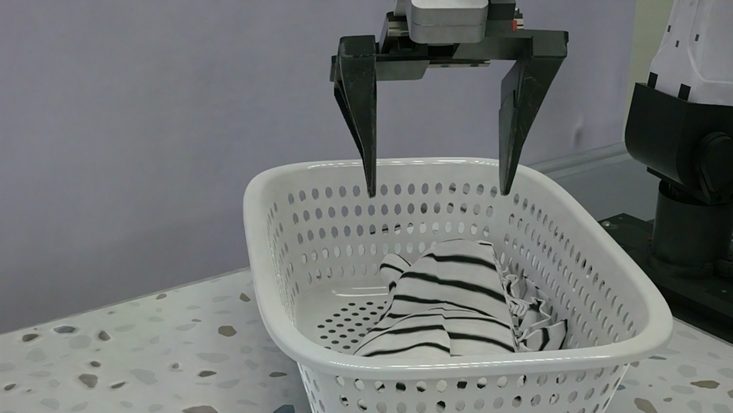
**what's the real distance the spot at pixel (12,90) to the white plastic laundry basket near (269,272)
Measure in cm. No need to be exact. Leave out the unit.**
27

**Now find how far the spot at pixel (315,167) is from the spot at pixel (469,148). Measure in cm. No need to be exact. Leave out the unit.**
30

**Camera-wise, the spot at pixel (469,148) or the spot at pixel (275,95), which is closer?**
spot at pixel (275,95)

